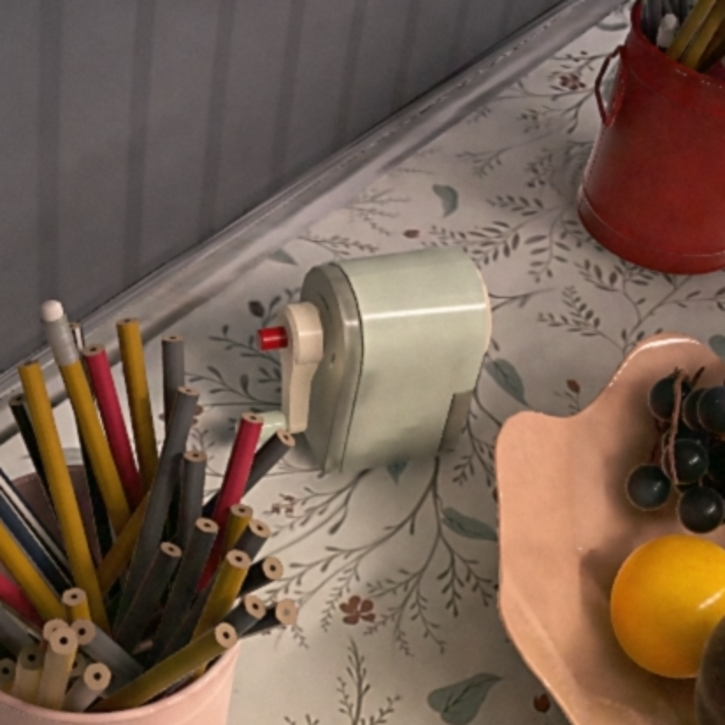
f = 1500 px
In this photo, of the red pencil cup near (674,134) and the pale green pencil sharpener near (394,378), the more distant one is the red pencil cup.
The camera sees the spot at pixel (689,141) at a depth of 728 millimetres.
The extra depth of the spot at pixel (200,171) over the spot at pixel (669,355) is 113 millimetres.
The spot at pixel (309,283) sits 622 millimetres from the camera.
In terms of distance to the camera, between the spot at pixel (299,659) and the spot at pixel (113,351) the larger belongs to the spot at pixel (113,351).
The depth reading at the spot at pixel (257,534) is 408 millimetres.
